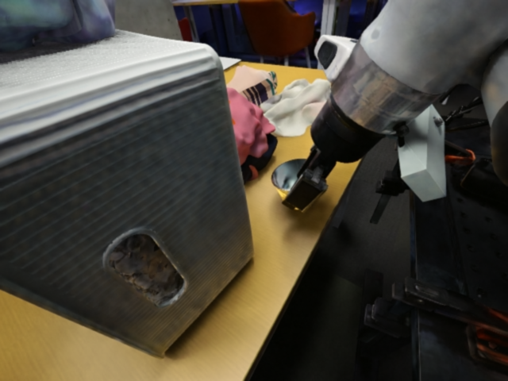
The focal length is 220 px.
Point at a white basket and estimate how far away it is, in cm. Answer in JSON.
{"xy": [91, 109], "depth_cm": 10.6}
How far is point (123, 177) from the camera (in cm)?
13.0
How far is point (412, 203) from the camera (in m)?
0.333
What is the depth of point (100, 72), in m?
0.111
